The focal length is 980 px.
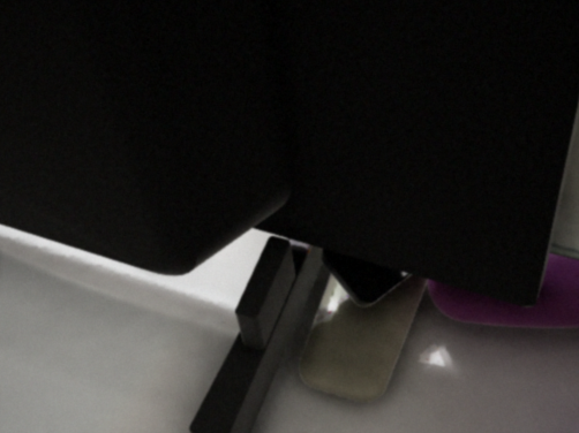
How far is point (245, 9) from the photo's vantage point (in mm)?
277

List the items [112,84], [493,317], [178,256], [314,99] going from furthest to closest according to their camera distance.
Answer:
[493,317] > [178,256] > [314,99] > [112,84]

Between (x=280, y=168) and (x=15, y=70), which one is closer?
(x=15, y=70)

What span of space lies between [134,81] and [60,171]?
0.06 meters

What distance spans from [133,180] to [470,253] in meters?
0.12

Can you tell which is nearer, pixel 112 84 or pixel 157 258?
pixel 112 84

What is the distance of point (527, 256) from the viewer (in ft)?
1.08

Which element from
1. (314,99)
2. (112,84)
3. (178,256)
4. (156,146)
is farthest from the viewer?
(178,256)

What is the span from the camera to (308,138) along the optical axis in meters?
0.33

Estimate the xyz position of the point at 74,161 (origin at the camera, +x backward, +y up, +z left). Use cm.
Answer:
(-30.0, 1.7, 6.6)

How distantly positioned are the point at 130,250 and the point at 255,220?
0.05 metres

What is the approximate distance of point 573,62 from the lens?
0.839 feet

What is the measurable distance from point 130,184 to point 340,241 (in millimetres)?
98

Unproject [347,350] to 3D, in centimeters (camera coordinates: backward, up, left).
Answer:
(-38.4, -5.3, -2.3)

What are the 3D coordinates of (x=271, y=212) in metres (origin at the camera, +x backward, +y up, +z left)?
(-0.357, 0.001, 0.007)

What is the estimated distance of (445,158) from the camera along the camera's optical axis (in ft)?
1.00

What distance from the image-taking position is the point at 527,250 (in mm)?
326

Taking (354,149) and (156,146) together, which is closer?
(156,146)

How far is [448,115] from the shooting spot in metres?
0.29

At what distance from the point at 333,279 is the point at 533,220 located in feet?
0.37

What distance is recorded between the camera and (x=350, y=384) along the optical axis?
377 millimetres

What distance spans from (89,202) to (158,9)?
8.6cm

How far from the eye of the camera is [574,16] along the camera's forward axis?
244 mm
